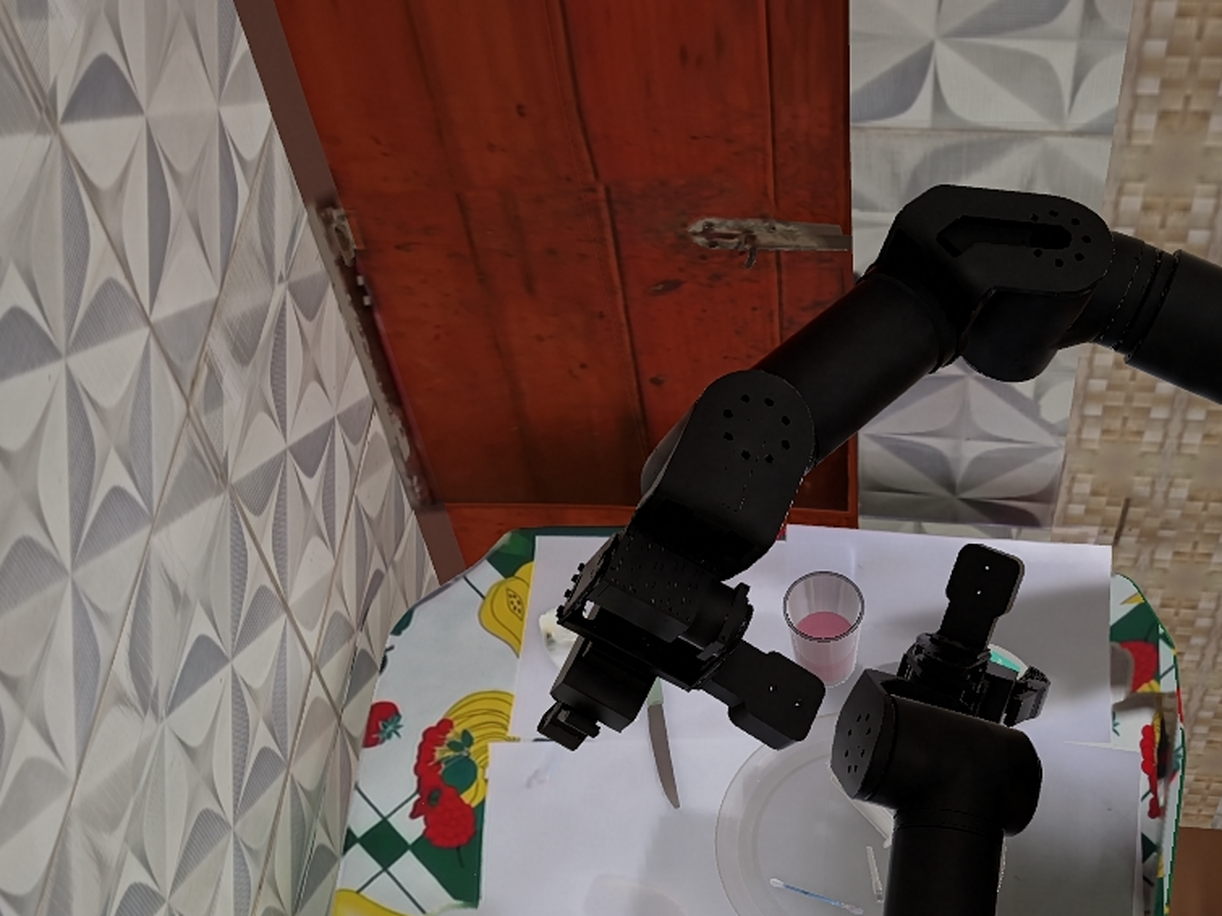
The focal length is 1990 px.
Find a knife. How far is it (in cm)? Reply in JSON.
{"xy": [661, 735], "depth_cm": 173.6}
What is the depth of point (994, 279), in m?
1.257
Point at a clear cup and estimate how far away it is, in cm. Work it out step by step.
Location: (811, 607)
Edge pixels: (788, 629), (861, 629)
Apparent size = 861 − 788 = 73 px
Physical size ≈ 6.1 cm
Distance from the camera = focal length × physical size / apparent size = 1990 × 6.1 / 73 = 166.3 cm
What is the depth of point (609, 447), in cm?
189.9
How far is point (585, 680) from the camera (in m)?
1.274
